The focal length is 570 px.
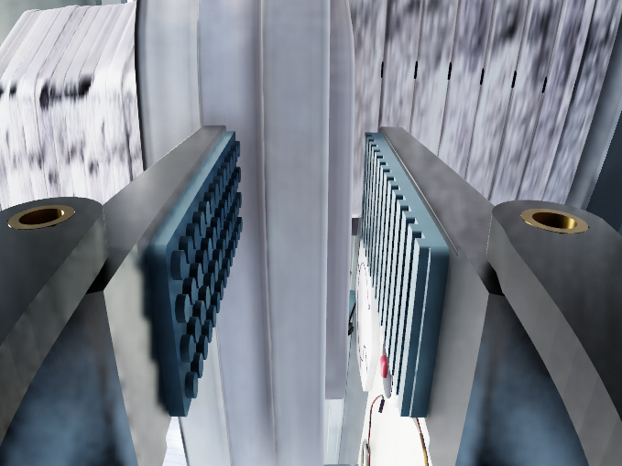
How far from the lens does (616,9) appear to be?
7.11 inches

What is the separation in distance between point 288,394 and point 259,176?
0.05 m

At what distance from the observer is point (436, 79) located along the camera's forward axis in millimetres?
207

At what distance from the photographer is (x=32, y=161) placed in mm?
459

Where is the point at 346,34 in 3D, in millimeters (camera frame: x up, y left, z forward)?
(67, -12, 185)

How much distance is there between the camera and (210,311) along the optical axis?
79 millimetres

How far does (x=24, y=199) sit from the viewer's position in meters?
0.47

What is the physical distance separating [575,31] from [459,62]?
0.151ft

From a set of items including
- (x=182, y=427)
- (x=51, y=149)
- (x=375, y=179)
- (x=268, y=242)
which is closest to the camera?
(x=375, y=179)

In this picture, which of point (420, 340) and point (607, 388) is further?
point (420, 340)

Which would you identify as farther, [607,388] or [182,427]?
[182,427]

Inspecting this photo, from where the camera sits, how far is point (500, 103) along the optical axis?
0.21 m

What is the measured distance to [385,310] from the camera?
80 millimetres

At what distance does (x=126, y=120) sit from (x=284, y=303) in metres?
0.38

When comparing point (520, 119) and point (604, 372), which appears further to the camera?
point (520, 119)

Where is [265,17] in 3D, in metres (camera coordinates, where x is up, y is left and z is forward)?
(0.039, 0.008, 0.100)

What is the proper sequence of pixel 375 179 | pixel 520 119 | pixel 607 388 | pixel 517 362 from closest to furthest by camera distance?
pixel 607 388 < pixel 517 362 < pixel 375 179 < pixel 520 119

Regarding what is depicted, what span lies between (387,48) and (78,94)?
0.33m

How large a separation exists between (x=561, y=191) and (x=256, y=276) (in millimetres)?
167

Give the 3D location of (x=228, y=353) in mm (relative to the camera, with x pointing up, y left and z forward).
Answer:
(-28, 20, 132)

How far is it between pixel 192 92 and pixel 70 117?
15.45 inches

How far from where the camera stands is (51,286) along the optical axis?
0.04 m

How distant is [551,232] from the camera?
0.142ft
